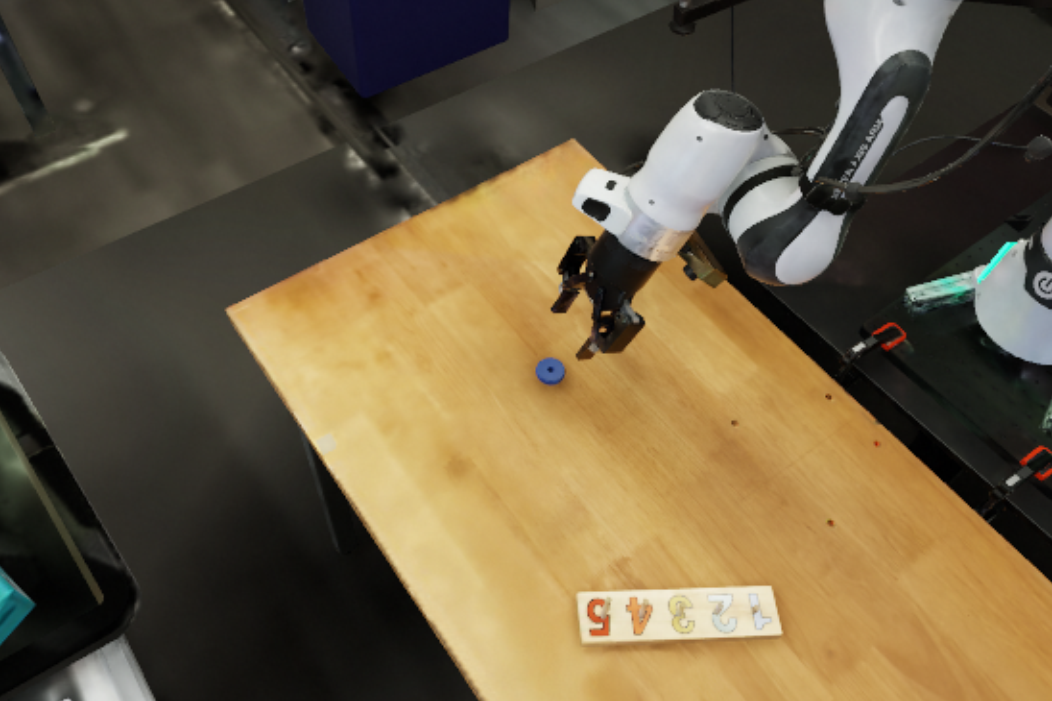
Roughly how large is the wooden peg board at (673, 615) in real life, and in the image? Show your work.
Real size ≈ 21.6 cm
Endpoints: (578, 619), (777, 612)
Size in pixels = √((777 − 578)² + (619 − 612)²) = 199 px
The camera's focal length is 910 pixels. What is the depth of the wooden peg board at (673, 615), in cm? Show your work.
Depth = focal length × real size / size in pixels = 910 × 21.6 / 199 = 98.8 cm
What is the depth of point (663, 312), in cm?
124.2
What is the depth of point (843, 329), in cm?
122.6
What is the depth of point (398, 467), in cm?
109.7
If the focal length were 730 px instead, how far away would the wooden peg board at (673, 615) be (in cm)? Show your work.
Depth = focal length × real size / size in pixels = 730 × 21.6 / 199 = 79.2 cm
